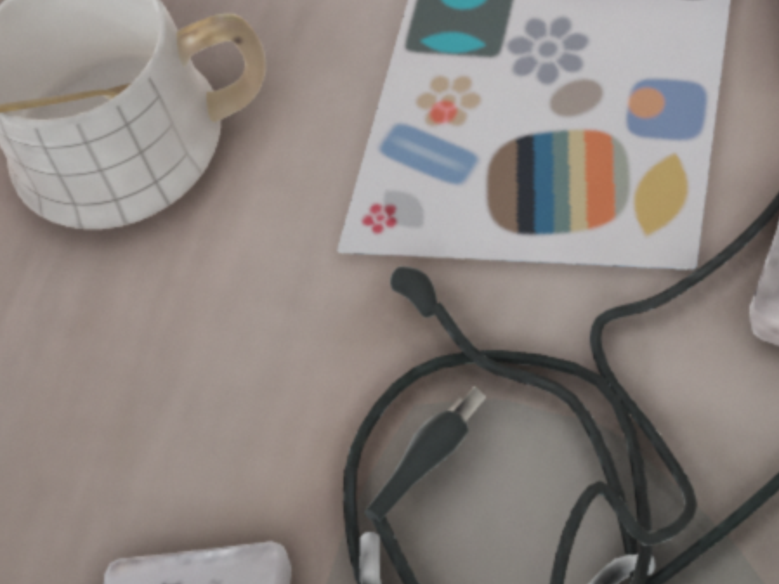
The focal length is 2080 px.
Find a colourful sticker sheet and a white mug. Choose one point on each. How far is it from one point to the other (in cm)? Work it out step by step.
Colourful sticker sheet: at (615, 136), depth: about 84.8 cm
White mug: at (84, 30), depth: about 86.5 cm
Difference in the image plane: about 22.5 cm
Depth difference = 86.5 - 84.8 = 1.7 cm
Distance = sqrt(difference in the image plane^2 + depth difference^2) = sqrt(22.5^2 + 1.7^2) = 22.6 cm
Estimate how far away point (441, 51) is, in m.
0.886
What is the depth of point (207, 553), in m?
0.740
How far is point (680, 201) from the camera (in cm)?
82.4
